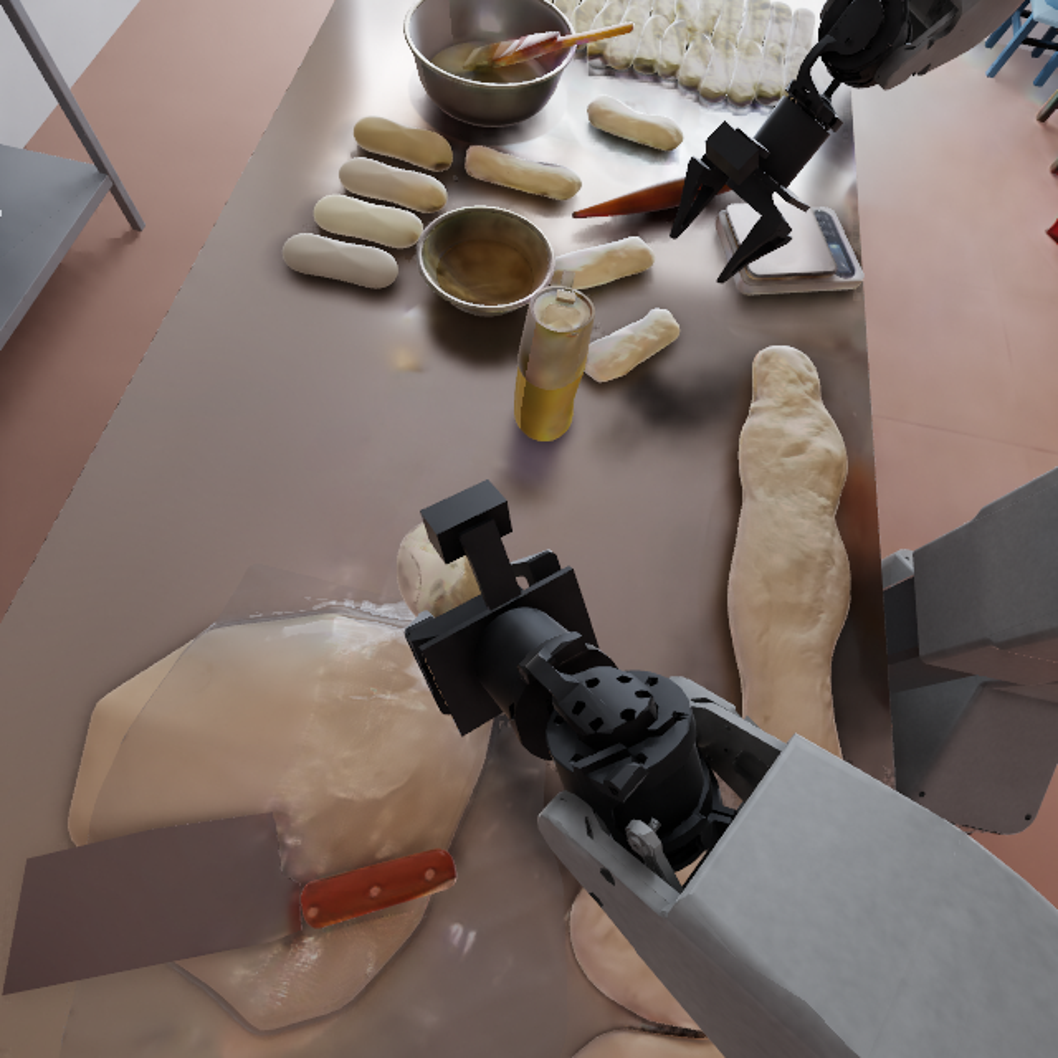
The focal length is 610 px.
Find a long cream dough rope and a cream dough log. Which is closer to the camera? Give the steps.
Long cream dough rope: at (776, 471), depth ≈ 65.4 cm
Cream dough log: at (428, 197), depth ≈ 78.1 cm
Comparison: 65.4 < 78.1
Closer to the camera: long cream dough rope
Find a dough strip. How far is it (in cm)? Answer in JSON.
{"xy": [759, 9], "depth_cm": 103.5}
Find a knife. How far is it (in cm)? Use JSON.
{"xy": [60, 911], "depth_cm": 41.9}
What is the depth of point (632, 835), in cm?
21.7
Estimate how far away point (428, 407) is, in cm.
68.6
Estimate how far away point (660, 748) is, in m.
0.233
